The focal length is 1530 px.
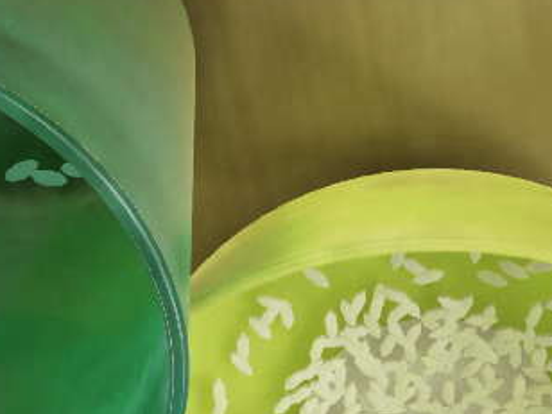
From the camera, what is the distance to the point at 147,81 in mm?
187

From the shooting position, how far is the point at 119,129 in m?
0.167

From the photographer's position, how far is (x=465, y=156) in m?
0.244

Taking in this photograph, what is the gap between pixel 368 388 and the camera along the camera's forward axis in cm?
26.1

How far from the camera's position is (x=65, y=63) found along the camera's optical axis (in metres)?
0.168

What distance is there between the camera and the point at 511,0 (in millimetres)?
231

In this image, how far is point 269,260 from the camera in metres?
0.205

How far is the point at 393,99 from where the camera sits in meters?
0.240

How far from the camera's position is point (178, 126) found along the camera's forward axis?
0.194 metres

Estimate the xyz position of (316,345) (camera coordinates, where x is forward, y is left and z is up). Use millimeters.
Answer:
(257, -7, -23)
